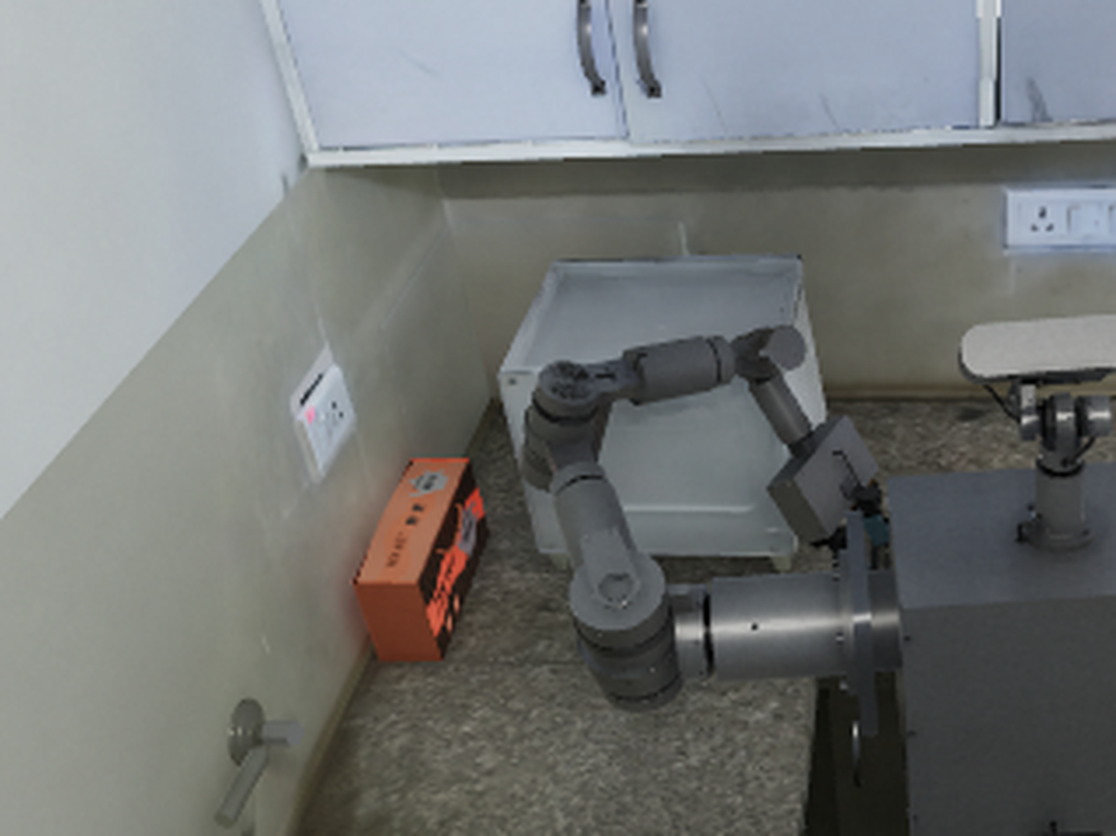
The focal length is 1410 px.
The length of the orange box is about 0.30 meters.
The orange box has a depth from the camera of 1.90 meters.
